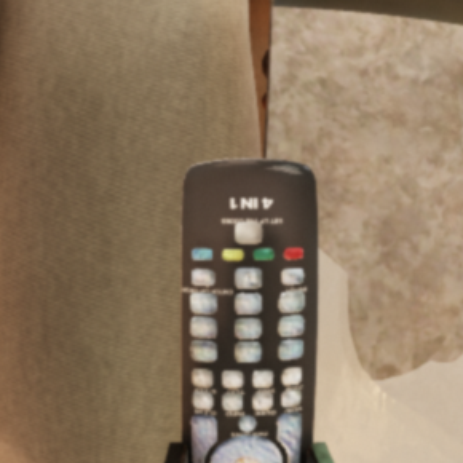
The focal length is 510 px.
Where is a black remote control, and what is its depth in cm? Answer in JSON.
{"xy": [237, 337], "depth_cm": 16.3}
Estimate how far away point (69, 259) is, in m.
0.301
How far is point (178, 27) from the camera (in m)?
0.303
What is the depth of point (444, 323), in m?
0.434
